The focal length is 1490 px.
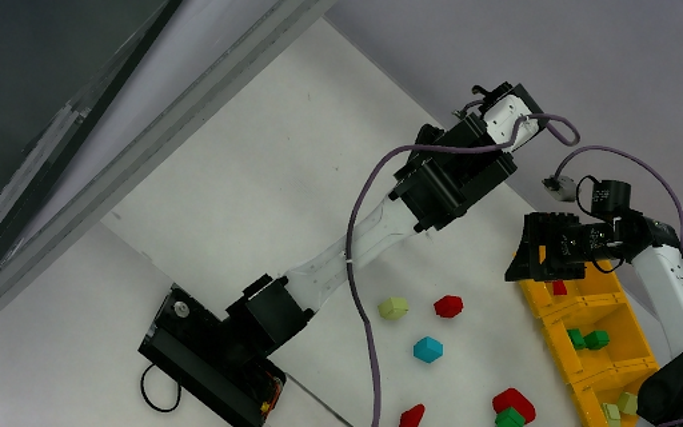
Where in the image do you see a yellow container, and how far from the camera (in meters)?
(628, 342), 2.544 meters

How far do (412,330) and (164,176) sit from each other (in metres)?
0.462

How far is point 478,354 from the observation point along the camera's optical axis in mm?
2351

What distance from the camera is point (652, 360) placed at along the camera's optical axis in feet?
8.242

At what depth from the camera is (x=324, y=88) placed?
2438 mm

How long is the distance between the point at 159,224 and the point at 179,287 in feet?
0.312

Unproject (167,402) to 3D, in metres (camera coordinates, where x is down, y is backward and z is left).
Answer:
(0.240, -1.895, 0.221)

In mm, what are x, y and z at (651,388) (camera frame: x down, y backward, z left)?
(238, -2023, -421)

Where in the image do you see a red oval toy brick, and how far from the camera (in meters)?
(527, 408), 2.310 meters

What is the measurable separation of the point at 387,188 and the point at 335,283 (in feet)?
1.809

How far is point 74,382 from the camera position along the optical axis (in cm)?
181.6

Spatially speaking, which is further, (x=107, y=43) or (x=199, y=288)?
(x=107, y=43)

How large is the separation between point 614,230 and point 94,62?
4.965 ft

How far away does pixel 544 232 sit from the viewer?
2.259m

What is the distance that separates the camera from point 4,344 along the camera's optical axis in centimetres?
177.8

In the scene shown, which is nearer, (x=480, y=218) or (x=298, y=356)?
(x=298, y=356)

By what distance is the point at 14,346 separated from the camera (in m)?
1.786

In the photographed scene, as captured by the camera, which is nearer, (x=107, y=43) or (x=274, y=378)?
(x=274, y=378)

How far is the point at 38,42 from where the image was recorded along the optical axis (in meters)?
3.197
